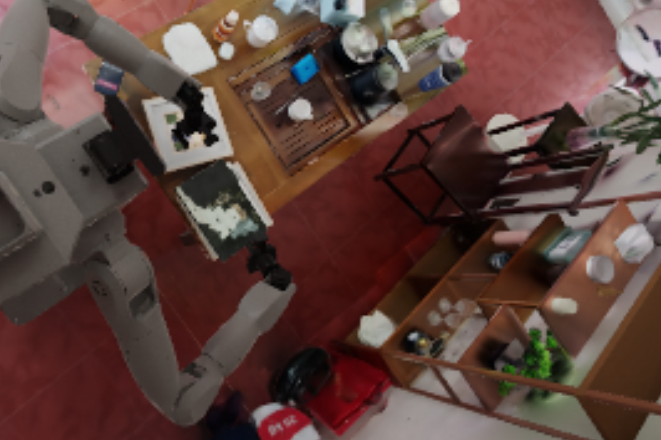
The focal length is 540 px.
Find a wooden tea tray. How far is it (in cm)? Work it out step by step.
Position in the image: (326, 113)
Edges: (275, 74), (324, 151)
Span in pixels = √((324 − 275)² + (151 − 74)²) = 91 px
Actual span ≈ 35.8 cm
Depth = focal length × actual span ÷ span in pixels = 540 × 35.8 ÷ 91 = 212.4 cm
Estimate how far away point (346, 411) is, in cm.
236.3
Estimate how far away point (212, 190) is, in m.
1.824
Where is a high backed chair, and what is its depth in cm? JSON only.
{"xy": [458, 152], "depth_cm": 272.0}
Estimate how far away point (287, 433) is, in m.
2.446
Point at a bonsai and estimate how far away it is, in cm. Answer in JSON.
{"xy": [510, 351], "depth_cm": 197.3}
